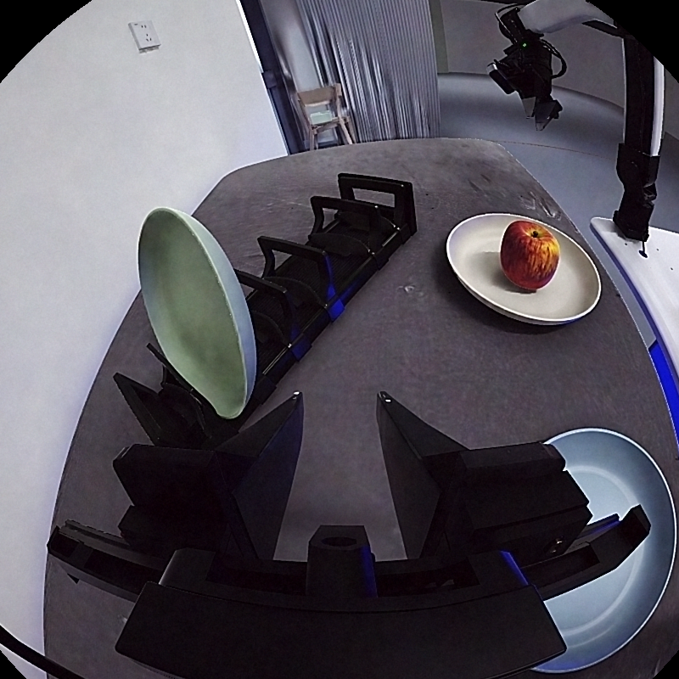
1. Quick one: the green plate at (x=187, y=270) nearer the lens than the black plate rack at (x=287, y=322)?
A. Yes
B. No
A
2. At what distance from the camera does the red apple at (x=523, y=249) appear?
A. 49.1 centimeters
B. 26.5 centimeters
B
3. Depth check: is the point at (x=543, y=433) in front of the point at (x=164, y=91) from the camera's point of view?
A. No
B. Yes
B
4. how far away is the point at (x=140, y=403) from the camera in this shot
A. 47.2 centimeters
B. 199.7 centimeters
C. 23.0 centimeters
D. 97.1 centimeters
C
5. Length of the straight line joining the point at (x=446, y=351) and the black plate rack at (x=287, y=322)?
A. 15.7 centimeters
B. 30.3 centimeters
A
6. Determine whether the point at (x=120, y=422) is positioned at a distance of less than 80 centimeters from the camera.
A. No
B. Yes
B
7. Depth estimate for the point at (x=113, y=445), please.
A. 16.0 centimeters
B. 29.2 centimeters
B
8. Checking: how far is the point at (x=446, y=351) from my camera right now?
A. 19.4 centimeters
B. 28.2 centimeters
B
